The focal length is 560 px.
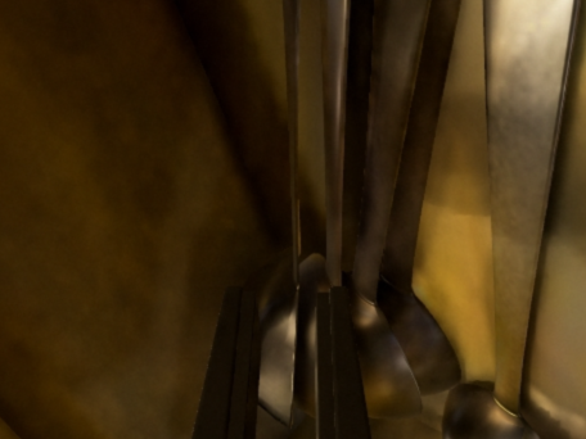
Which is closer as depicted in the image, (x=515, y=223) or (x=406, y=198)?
(x=515, y=223)

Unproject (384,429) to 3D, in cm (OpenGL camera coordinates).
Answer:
(4.3, -9.7, -25.7)

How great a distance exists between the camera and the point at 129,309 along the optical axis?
0.200 meters

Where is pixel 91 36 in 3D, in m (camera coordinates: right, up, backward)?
(-0.062, 0.057, -0.174)

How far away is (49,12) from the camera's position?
0.164 metres

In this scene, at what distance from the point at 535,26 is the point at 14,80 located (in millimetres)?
138

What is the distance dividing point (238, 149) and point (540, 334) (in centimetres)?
12.6

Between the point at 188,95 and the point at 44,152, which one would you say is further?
the point at 188,95

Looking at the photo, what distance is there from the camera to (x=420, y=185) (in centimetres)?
15.8

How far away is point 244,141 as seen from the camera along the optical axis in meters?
0.213

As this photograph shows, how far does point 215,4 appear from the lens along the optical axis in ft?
0.578

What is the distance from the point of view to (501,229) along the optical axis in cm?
14.2

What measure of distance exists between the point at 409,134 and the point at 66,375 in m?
0.137

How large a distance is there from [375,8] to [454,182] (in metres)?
0.052

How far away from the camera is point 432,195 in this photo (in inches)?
6.29

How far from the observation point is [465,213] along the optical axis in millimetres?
155

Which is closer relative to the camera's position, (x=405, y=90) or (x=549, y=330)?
(x=405, y=90)
